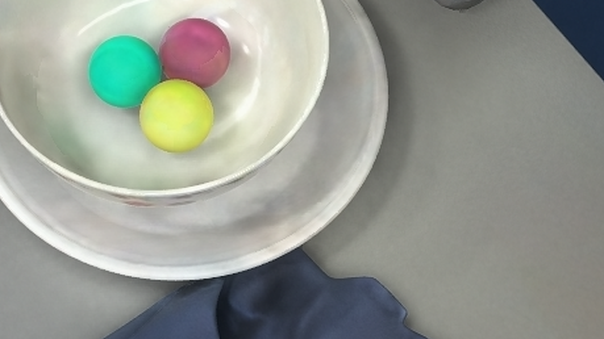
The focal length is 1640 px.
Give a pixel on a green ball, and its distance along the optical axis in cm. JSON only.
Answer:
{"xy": [111, 66], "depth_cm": 86.9}

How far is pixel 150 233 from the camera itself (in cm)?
87.7

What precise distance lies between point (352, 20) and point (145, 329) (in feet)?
0.693

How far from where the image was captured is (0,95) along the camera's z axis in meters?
0.838

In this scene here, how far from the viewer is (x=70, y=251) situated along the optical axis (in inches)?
33.28

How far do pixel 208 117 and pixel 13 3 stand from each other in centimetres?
12.0

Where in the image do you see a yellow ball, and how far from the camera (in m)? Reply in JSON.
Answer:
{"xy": [183, 117], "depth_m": 0.858}

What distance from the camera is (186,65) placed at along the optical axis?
876 mm

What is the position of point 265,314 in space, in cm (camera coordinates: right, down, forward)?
(-1.9, 7.5, 85.4)

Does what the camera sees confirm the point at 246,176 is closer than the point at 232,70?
Yes

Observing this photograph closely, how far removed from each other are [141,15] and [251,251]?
0.521 feet

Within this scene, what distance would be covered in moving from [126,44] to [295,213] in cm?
12.7

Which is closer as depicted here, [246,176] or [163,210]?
[246,176]

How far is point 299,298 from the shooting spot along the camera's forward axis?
863 millimetres

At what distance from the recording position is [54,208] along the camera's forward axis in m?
0.867

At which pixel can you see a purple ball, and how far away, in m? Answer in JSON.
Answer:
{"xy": [184, 55], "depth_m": 0.874}

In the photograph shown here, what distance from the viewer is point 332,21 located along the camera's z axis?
924 mm

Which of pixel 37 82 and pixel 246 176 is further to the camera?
pixel 37 82

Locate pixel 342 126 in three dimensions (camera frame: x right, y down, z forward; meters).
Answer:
(0.022, -0.023, 0.900)

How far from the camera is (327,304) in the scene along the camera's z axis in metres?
0.852
